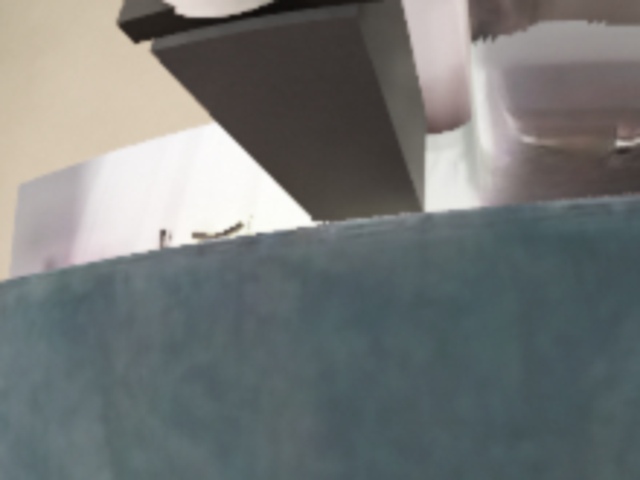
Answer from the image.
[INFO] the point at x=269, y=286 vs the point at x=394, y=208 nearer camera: The point at x=269, y=286
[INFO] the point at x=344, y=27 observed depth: 32 centimeters
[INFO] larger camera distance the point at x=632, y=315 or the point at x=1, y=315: The point at x=1, y=315
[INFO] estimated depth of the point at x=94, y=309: 30 centimeters
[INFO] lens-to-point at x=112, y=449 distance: 28 centimeters
